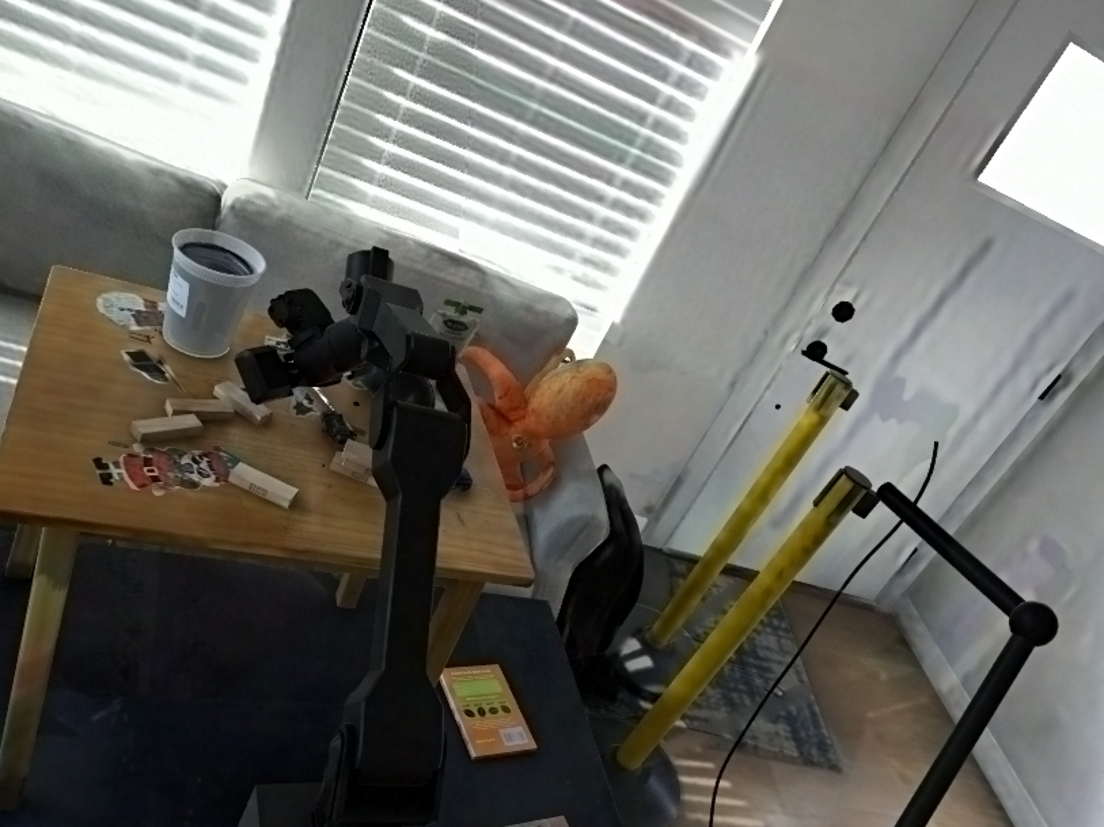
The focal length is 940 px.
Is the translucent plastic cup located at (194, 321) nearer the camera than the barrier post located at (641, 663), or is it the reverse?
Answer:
The translucent plastic cup.
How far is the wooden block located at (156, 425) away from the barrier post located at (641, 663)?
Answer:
1.74 metres.
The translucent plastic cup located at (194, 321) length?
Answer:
0.17 metres.
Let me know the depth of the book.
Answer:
1.72 metres.
